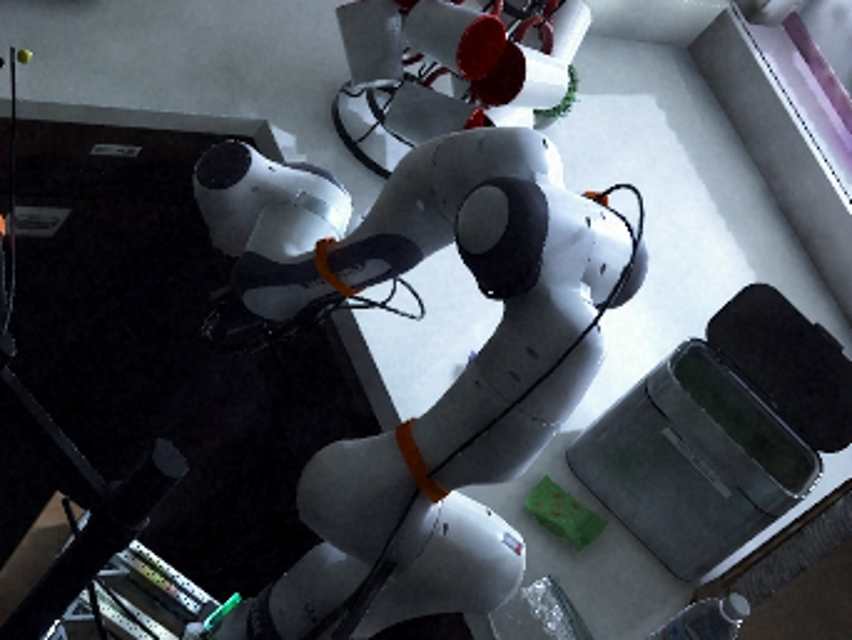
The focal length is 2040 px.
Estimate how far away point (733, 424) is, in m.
2.67
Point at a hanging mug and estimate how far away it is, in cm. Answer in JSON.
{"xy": [477, 41], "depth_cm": 271.6}
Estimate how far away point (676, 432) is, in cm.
258.5
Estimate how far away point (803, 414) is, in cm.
261.5
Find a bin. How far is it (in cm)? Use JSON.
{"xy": [773, 394], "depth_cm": 262.3}
